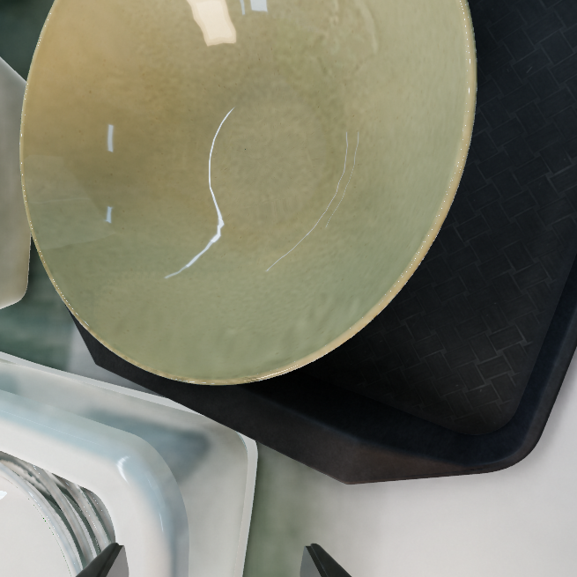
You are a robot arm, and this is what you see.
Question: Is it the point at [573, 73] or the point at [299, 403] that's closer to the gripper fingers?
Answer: the point at [299, 403]

